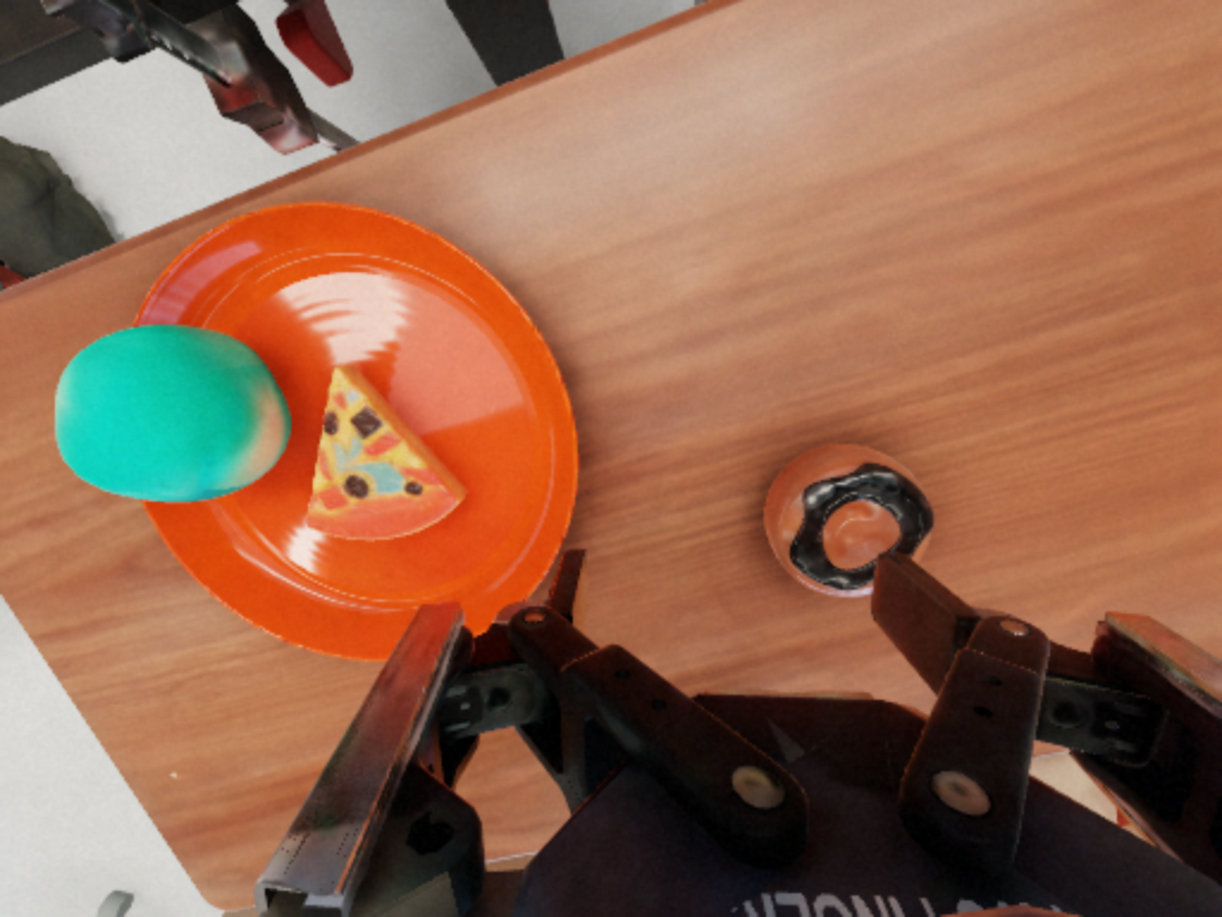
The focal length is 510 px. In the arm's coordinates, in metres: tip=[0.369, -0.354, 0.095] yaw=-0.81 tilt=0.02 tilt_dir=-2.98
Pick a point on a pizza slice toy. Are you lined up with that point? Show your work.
Pizza slice toy: at (390, 485)
Going straight down, the gripper lands at: (701, 502)
Error right in the picture ≈ -0.126 m
Error up in the picture ≈ 0.013 m
Picture right, in the arm's axes = (cos(yaw), sin(yaw)) = (cos(-0.81), sin(-0.81)) = (0.689, -0.724)
Picture up, in the arm's axes = (-sin(yaw), cos(yaw)) = (0.724, 0.689)
Move = error right × picture right + error up × picture up = -0.126 × (0.689, -0.724) + 0.013 × (0.724, 0.689) = (-0.077, 0.100) m
Goal = tip + move = (0.369, -0.354) + (-0.077, 0.100) = (0.292, -0.254) m
Length of the move = √((-0.077)² + 0.100²) = 0.126 m
Lined up (within 0.02 m)? 0.126 ≥ 0.02, so no
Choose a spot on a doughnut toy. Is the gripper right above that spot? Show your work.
Doughnut toy: at (848, 507)
Going straight down, the gripper lands at: (701, 502)
Error right in the picture ≈ 0.051 m
Error up in the picture ≈ 0.008 m
Picture right, in the arm's axes = (cos(yaw), sin(yaw)) = (cos(-0.81), sin(-0.81)) = (0.689, -0.724)
Picture up, in the arm's axes = (-sin(yaw), cos(yaw)) = (0.724, 0.689)
Move = error right × picture right + error up × picture up = 0.051 × (0.689, -0.724) + 0.008 × (0.724, 0.689) = (0.041, -0.031) m
Goal = tip + move = (0.369, -0.354) + (0.041, -0.031) = (0.410, -0.385) m
Length of the move = √(0.041² + (-0.031)²) = 0.051 m
Lined up (within 0.02 m)? 0.051 ≥ 0.02, so no
